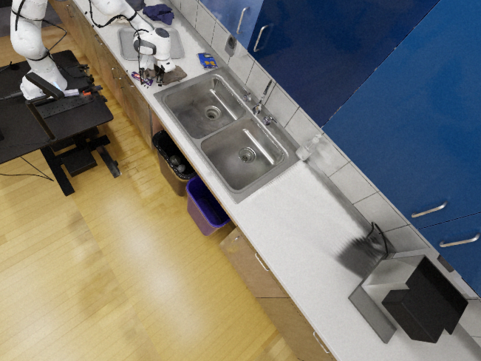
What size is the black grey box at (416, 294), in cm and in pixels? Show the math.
True span ≈ 40.1 cm
Edge pixels: (376, 333), (441, 272)
Span in the image = √((441 − 376)² + (333 − 272)²) = 89 px
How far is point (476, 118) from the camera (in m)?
0.59
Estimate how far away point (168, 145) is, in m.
2.04
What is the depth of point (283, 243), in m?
1.32
